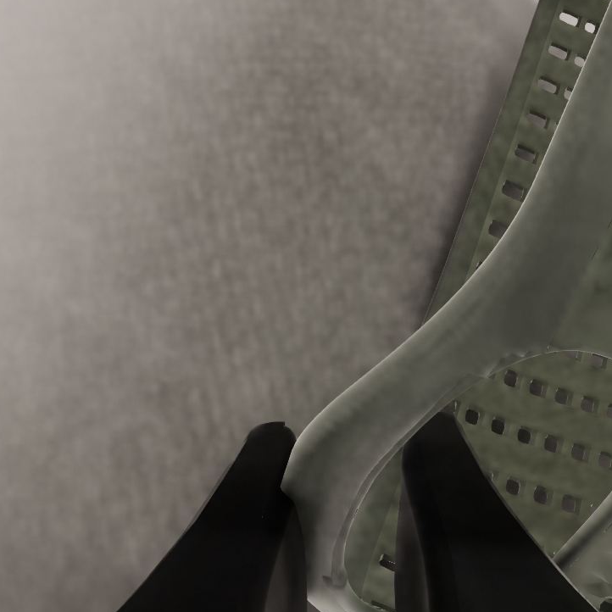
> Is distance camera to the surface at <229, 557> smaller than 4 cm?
No.
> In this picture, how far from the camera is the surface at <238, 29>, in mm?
Around 206 mm.
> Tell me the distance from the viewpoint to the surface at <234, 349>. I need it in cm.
It's about 17.6 cm away.
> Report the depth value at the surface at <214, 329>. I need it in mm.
Approximately 175 mm.
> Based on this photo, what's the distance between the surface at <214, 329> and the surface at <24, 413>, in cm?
Around 3.7 cm, point to point.
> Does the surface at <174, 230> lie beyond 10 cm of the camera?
Yes.
